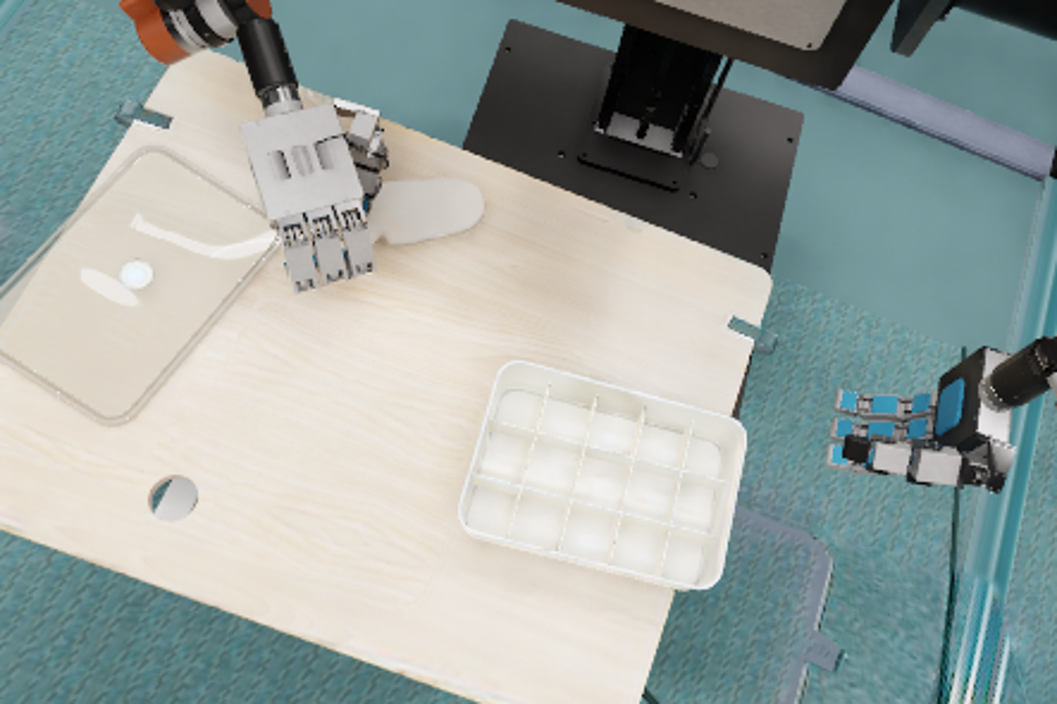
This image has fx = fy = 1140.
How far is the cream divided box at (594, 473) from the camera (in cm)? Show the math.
True size ~ 30.3 cm
Endpoints: (477, 444), (734, 508)
Apparent size = sqrt((734 - 477)**2 + (508 - 444)**2) = 265 px
Distance = focal length * true size / apparent size = 1140 * 30.3 / 265 = 130.3 cm
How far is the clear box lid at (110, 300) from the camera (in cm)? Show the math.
True size ~ 30.1 cm
Endpoints: (37, 386), (215, 179)
Apparent size = sqrt((215 - 37)**2 + (386 - 179)**2) = 273 px
Distance = focal length * true size / apparent size = 1140 * 30.1 / 273 = 125.7 cm
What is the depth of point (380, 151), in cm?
131.1
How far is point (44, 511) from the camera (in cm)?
119.1
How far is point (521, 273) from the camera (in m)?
1.406
